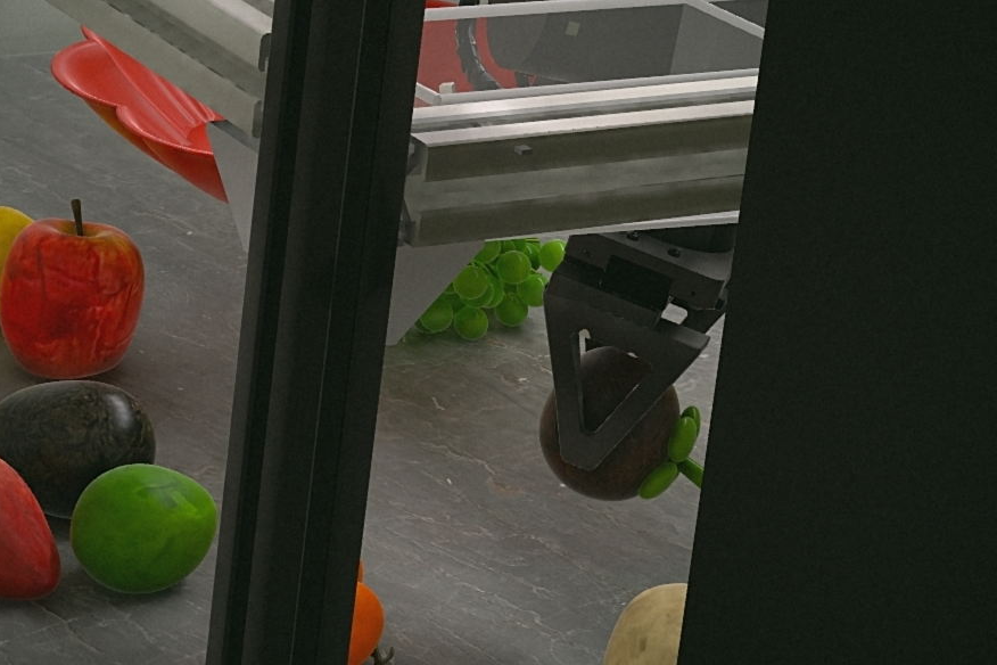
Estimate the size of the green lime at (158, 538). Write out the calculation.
Real size ≈ 5.9 cm
Endpoints: (79, 498), (202, 560)
Size in the image = √((202 − 79)² + (560 − 498)²) = 138 px
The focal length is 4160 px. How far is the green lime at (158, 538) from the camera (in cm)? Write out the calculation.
Distance = focal length × real size ÷ size in the image = 4160 × 5.9 ÷ 138 = 177.9 cm
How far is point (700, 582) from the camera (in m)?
0.97
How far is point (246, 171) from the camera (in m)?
1.14
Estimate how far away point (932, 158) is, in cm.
88.1
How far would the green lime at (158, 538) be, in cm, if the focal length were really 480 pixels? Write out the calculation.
Distance = focal length × real size ÷ size in the image = 480 × 5.9 ÷ 138 = 20.5 cm
